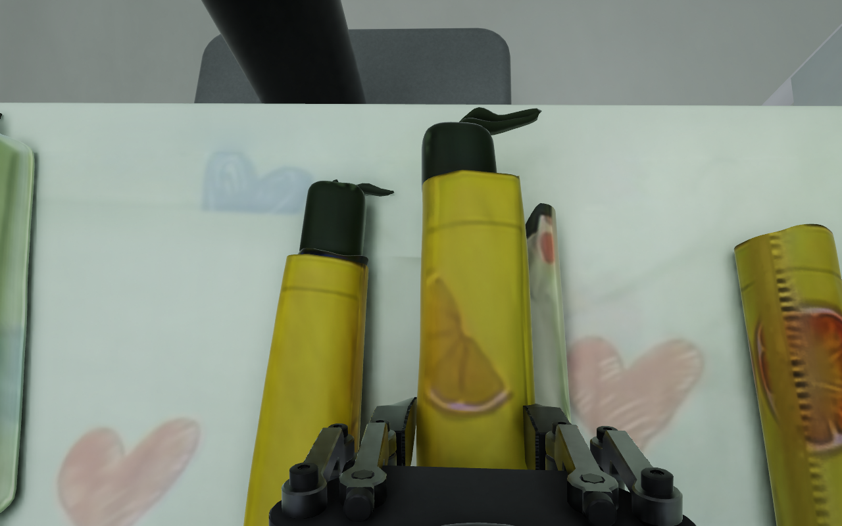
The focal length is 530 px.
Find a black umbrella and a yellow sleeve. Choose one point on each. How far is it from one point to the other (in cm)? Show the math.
Black umbrella: pixel (337, 225), depth ≈ 31.2 cm
Yellow sleeve: pixel (466, 339), depth ≈ 21.0 cm
Difference in the image plane ≈ 8.5 cm
Depth difference = 31.2 − 21.0 = 10.2 cm
Straight-line distance = √(difference in the image plane² + depth difference²) = √(8.5² + 10.2²) = 13.3 cm
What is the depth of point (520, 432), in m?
0.20
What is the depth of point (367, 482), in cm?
11.9
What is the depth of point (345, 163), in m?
0.36
